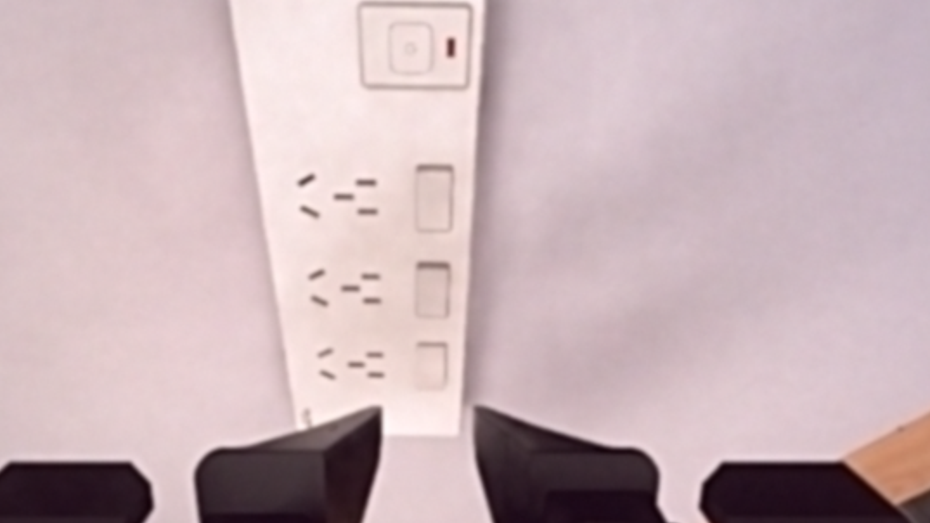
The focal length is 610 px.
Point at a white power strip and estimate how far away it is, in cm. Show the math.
Location: (404, 160)
Edge pixels: (256, 182), (474, 195)
Size in pixels = √((474 - 256)² + (195 - 182)²) = 218 px
True size ≈ 8.6 cm
Distance = focal length · true size / size in pixels = 610 · 8.6 / 218 = 24.1 cm
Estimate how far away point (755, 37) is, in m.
0.23
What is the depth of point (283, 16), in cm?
20.6
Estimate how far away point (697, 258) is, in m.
0.29
